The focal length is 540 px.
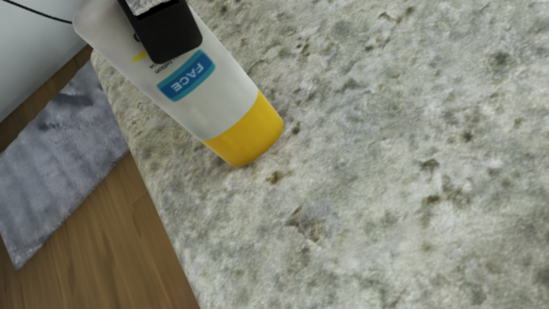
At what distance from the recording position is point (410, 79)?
265 mm

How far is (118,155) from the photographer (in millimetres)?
1784

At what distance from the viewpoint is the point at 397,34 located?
0.285m

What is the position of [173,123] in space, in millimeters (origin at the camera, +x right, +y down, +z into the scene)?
(-63, -20, 341)

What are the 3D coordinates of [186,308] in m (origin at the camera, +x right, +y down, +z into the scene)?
(-0.218, 0.381, 1.348)

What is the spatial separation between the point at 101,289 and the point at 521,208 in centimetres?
148.8

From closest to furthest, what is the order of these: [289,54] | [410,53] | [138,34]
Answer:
[138,34] → [410,53] → [289,54]

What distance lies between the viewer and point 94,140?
1.888 meters

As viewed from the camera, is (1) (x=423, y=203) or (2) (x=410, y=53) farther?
(2) (x=410, y=53)

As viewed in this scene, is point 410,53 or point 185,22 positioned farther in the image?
point 410,53

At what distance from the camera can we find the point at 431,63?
0.867 ft

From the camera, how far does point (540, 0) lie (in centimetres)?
25.1

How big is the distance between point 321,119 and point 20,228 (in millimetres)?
1818

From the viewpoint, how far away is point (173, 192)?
308 millimetres

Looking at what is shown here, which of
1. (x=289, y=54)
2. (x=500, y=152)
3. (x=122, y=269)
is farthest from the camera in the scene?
(x=122, y=269)

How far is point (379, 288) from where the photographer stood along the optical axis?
0.720 feet

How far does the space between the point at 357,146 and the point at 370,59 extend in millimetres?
53

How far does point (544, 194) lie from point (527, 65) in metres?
0.063

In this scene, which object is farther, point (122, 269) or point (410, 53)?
point (122, 269)

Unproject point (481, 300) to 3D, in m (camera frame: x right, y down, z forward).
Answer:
(0.075, 0.053, 0.198)

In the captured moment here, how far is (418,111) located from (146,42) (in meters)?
0.128

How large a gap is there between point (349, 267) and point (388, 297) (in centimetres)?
2.2

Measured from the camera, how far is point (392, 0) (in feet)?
0.983
